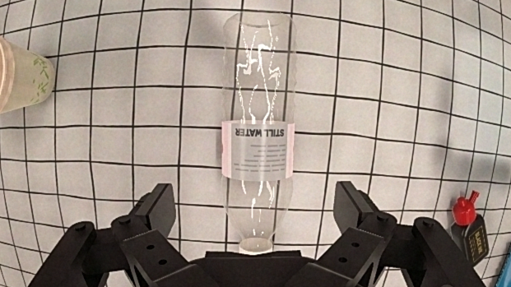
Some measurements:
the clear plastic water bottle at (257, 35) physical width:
5.6 centimetres
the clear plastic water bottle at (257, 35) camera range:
19.3 centimetres
